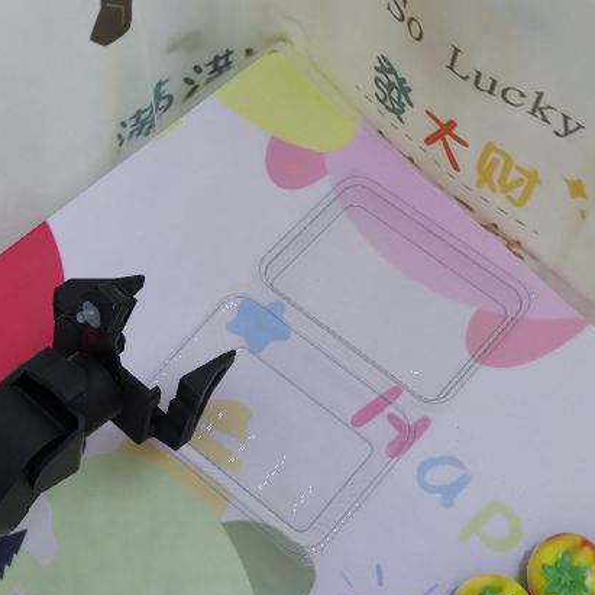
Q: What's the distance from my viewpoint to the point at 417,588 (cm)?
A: 101.8
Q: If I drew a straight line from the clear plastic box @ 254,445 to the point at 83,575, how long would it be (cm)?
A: 19.3
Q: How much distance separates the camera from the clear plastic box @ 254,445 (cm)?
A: 106.9
